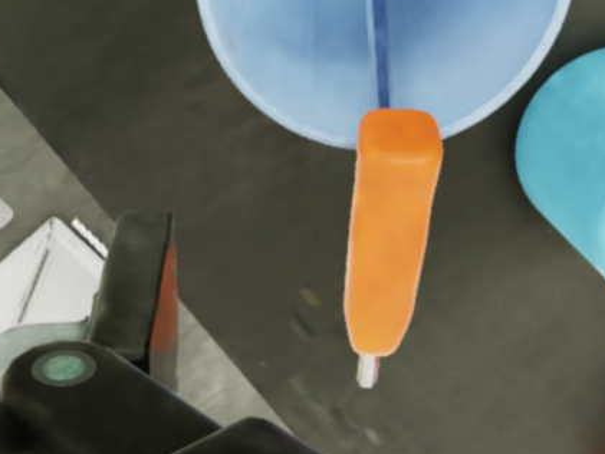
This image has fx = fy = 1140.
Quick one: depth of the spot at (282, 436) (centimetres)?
Maybe 9.0 centimetres.
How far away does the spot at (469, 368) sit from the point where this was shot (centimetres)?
Its depth is about 48.0 centimetres.
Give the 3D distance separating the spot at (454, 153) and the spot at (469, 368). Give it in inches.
3.8 inches
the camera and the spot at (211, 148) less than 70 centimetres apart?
Yes.
